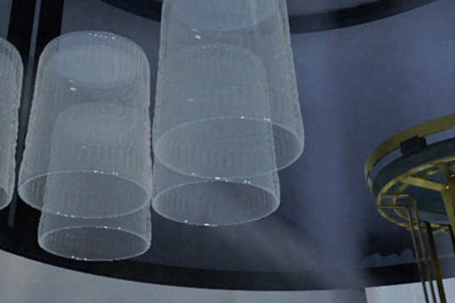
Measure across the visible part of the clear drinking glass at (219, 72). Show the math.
Real span: about 7.2 cm
Endpoints: (157, 72), (294, 72)
Span in the image = 294 - 157 = 137 px
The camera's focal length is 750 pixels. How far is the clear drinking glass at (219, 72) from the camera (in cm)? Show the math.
Depth = focal length * real span / span in the image = 750 * 7.2 / 137 = 39.4 cm
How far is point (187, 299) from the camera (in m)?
1.515
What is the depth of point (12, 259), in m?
1.141
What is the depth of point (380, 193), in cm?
61.1
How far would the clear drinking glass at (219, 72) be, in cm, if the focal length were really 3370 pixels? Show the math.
Depth = focal length * real span / span in the image = 3370 * 7.2 / 137 = 177.1 cm
